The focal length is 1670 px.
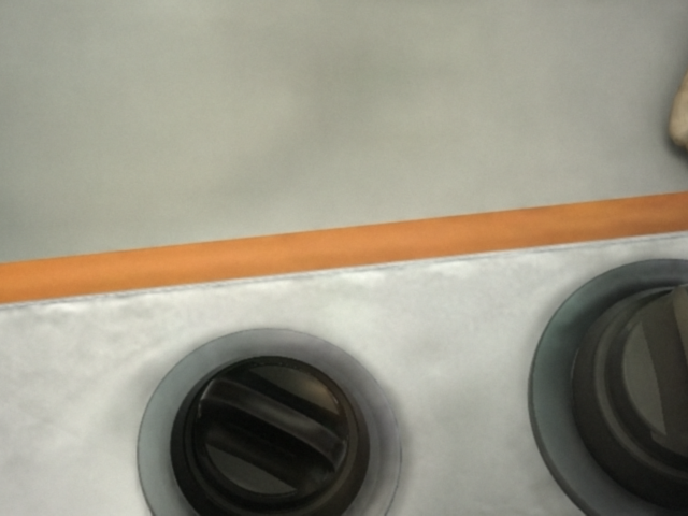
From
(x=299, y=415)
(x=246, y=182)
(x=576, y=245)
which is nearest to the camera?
(x=299, y=415)

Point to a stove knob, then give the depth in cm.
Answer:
(264, 466), 29.2 cm

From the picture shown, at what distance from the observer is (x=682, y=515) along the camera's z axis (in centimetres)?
30.5

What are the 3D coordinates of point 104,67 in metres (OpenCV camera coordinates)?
(-0.146, -0.117, 1.020)

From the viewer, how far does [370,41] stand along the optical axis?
3.421ft

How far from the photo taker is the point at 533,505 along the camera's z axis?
30.7 centimetres

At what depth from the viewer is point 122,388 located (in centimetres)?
31.1

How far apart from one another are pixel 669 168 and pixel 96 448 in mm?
759

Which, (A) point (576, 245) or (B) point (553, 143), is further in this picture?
(B) point (553, 143)

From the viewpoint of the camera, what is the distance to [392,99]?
3.365 feet

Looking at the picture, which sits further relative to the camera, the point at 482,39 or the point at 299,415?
the point at 482,39

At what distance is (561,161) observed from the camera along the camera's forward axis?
1.015 m

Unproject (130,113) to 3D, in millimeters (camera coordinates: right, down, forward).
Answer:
(-129, -87, 1008)

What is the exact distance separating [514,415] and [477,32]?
75.9 cm

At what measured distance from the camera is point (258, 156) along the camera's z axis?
3.285 ft

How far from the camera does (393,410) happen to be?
1.027 feet

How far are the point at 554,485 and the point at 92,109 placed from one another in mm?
736

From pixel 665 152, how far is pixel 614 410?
741mm
